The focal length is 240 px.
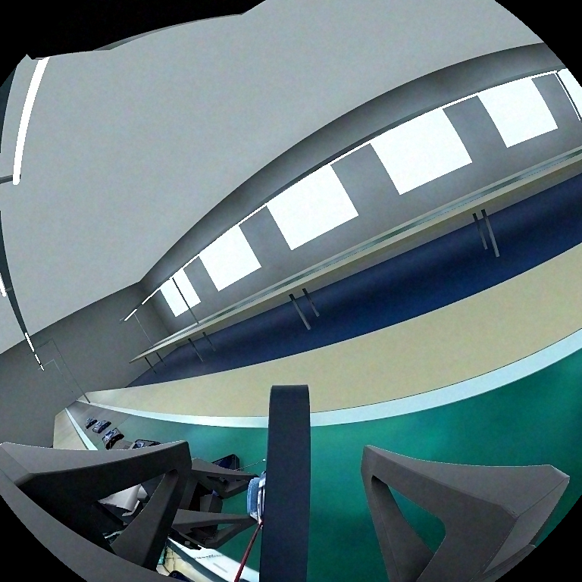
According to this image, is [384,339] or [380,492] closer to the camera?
[380,492]

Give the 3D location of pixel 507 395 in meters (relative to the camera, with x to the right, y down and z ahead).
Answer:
(0.414, 0.199, 0.307)

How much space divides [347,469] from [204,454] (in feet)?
1.626

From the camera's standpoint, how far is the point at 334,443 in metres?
0.473

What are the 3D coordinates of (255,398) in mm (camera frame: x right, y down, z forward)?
(-133, 408, 857)

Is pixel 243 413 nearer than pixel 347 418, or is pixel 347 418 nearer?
pixel 347 418

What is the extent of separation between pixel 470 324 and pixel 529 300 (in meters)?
0.207

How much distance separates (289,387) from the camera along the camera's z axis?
4.31 inches

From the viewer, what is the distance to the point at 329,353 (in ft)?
3.013

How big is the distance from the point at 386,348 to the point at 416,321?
0.507 ft

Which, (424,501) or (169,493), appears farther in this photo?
(169,493)

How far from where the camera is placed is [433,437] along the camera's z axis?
1.132 ft

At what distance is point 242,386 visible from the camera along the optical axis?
3.332 feet

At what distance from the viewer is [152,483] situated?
0.561ft

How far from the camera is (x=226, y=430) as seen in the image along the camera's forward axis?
725mm

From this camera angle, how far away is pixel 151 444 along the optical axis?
775 millimetres
